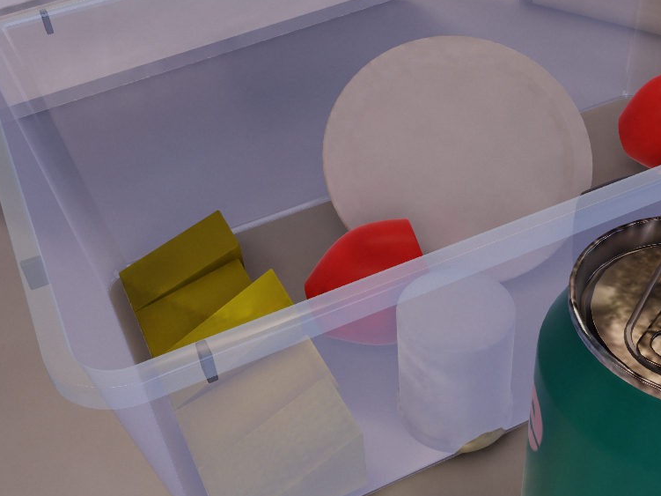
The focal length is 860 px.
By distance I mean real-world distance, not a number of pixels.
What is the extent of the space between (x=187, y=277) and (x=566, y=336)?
20.1 cm

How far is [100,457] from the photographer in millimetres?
305

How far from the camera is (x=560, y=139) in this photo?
14.45 inches

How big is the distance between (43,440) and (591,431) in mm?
214

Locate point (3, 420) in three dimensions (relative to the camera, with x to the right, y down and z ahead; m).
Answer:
(-0.122, 0.064, 0.322)

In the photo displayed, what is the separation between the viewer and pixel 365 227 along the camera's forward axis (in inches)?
12.45

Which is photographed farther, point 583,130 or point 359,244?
point 583,130

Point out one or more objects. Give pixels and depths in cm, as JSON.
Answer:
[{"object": "yellow block", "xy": [165, 262], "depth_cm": 35.8}]

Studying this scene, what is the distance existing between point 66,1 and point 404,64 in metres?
0.142

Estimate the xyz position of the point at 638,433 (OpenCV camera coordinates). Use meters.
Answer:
(0.058, 0.035, 0.163)

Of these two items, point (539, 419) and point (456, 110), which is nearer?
point (539, 419)

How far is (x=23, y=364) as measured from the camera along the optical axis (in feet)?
1.124

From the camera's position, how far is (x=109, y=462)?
30.3 cm

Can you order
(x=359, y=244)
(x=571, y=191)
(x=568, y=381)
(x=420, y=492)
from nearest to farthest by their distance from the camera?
(x=568, y=381) < (x=420, y=492) < (x=359, y=244) < (x=571, y=191)

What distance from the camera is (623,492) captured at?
0.562 feet

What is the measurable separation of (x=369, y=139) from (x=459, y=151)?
39 mm

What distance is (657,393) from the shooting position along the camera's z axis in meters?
0.157

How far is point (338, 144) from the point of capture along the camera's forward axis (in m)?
0.364
